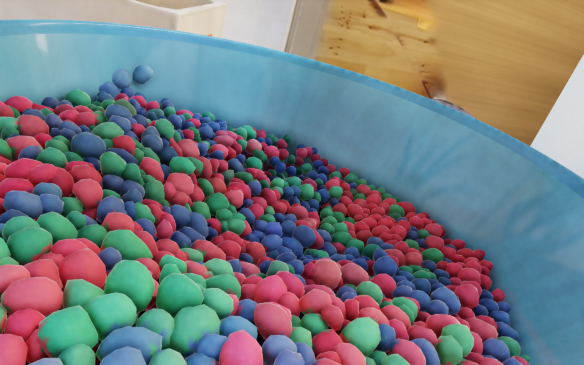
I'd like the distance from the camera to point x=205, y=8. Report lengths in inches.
11.3 inches
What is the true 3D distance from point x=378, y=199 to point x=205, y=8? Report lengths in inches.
8.3 inches
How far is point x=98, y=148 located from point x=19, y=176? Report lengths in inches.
0.8 inches
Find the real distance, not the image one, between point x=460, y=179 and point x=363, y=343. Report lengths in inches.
3.9 inches
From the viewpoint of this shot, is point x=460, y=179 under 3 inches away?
no
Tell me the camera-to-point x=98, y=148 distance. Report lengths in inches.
3.8 inches
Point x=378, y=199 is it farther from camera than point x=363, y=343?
yes
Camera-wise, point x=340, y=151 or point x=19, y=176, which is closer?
point x=19, y=176
